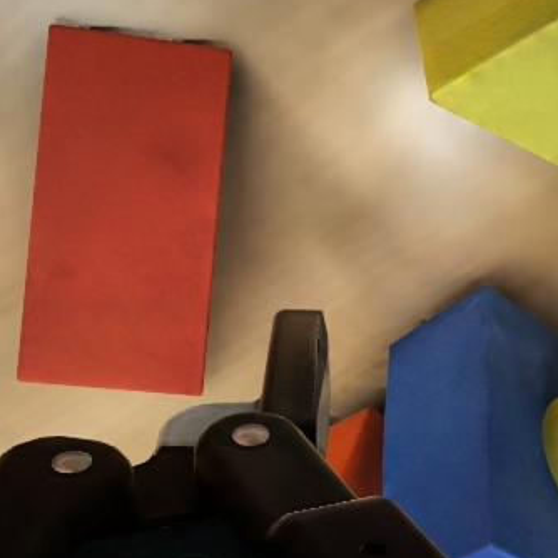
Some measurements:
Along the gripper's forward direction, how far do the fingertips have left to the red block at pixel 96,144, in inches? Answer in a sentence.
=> The forward offset of the red block at pixel 96,144 from the gripper's fingertips along the tool axis is 2.6 inches.
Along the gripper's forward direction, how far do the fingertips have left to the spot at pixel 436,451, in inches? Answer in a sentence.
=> The forward offset of the spot at pixel 436,451 from the gripper's fingertips along the tool axis is 2.5 inches.
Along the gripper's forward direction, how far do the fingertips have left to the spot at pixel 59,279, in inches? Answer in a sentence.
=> The forward offset of the spot at pixel 59,279 from the gripper's fingertips along the tool axis is 2.1 inches.
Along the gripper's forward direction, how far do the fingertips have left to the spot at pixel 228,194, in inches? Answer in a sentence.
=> The forward offset of the spot at pixel 228,194 from the gripper's fingertips along the tool axis is 3.7 inches.
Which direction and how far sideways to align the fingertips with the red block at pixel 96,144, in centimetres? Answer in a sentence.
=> To be in line with the red block at pixel 96,144, the fingertips should slide 7.5 centimetres to the left.
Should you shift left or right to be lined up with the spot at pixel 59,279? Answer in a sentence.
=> With the gripper as reference, the spot at pixel 59,279 sits to the left.
